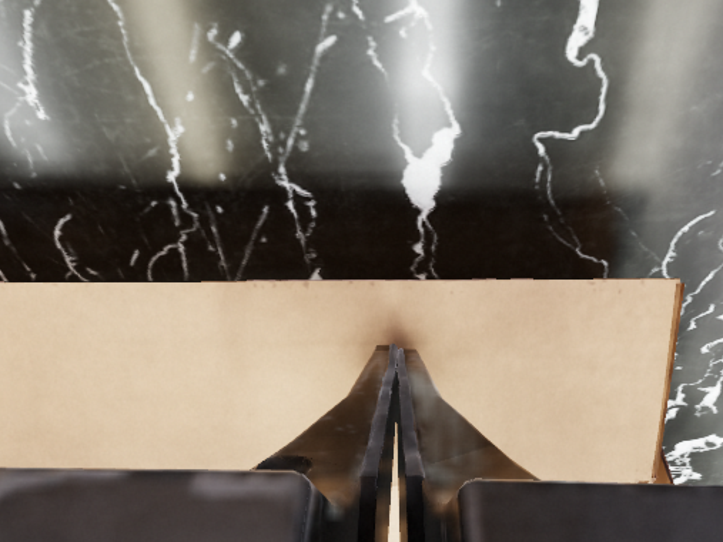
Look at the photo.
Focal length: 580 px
What distance separates the spot at pixel (428,4) from the camera in cm? Format: JSON

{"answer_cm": 13.5}

Kindly provide the distance between the spot at pixel (13,6) and the spot at pixel (344,404). In cm, please. Format: JSON

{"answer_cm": 11.7}

Can you tell me which is farther away, the spot at pixel (52,256) or the spot at pixel (57,450)? Format: JSON

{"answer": "spot at pixel (52,256)"}

Please determine how far apart the spot at pixel (57,450) and the spot at pixel (683,434) are. In cm, please. Format: JSON

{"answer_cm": 24.6}

Say which is more distant from the camera: the spot at pixel (73,161) or the spot at pixel (344,404). Format: JSON

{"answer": "spot at pixel (73,161)"}

What's the distance between the spot at pixel (428,4) and the spot at pixel (52,256) in cm? Format: JSON

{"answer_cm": 13.7}

The spot at pixel (13,6) is how far from the camera in cm? Format: JSON

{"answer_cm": 14.2}

